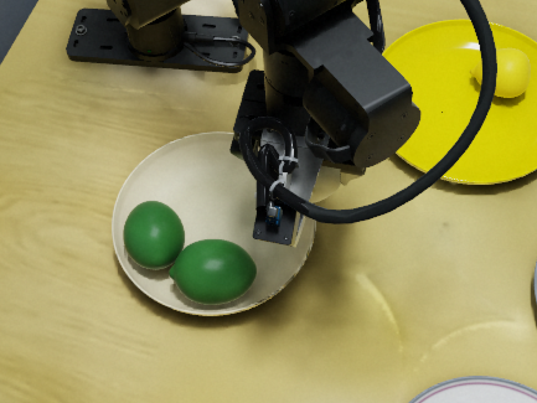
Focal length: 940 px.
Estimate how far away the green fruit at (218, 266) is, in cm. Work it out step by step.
Actual size ≈ 6.6 cm
Edge pixels: (187, 298), (239, 245)
Size in pixels = √((239 − 187)² + (298 − 245)²) = 74 px
Distance from the camera = focal length × actual size / size in pixels = 940 × 6.6 / 74 = 83.8 cm
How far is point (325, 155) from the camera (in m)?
0.634
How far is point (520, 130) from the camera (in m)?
0.935
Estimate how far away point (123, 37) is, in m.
1.045
